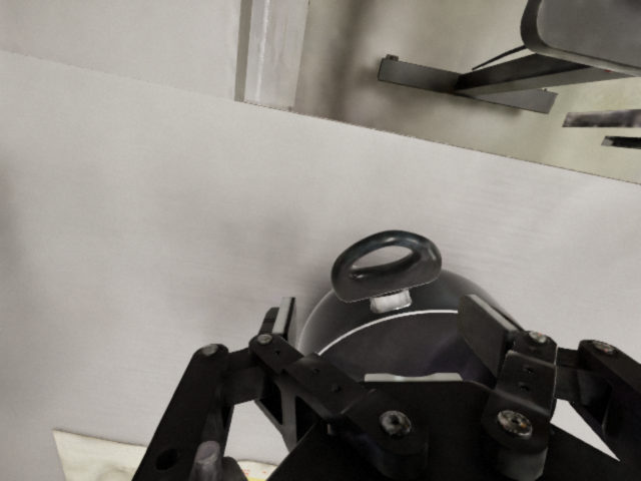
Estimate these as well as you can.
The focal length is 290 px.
(1) Camera-to-spot at pixel (219,480) range?
A: 0.033 m
B: 0.132 m
C: 0.066 m
D: 0.263 m
Solution: C: 0.066 m
(2) What's the depth to the spot at pixel (548,196)?
A: 0.135 m
B: 1.358 m
C: 0.291 m
D: 0.629 m
Solution: C: 0.291 m
(3) what depth is the spot at pixel (57,435) at
A: 0.984 m
B: 0.452 m
C: 2.138 m
Solution: B: 0.452 m
(4) Measure the spot at pixel (57,435) to the spot at pixel (219,480), straight line.
A: 0.898 m
B: 0.400 m
C: 0.600 m
D: 0.267 m
Solution: C: 0.600 m
(5) Which is closer to where the photo was taken from, the spot at pixel (343,375) or the spot at pixel (519,148)?
A: the spot at pixel (343,375)
B: the spot at pixel (519,148)
Solution: A: the spot at pixel (343,375)
(6) What depth would a depth sensor at the camera report for the spot at pixel (349,467)?
A: 0.063 m
B: 0.206 m
C: 0.035 m
D: 0.114 m
Solution: A: 0.063 m
(7) Checking: how far is the spot at pixel (349,467) from the spot at pixel (62,381)?
A: 0.528 m
B: 5.245 m
C: 2.440 m
D: 1.135 m
Solution: A: 0.528 m
(8) Tell me the distance between the camera and the spot at pixel (62,381).
A: 0.209 m
B: 0.410 m
C: 0.805 m
Solution: B: 0.410 m
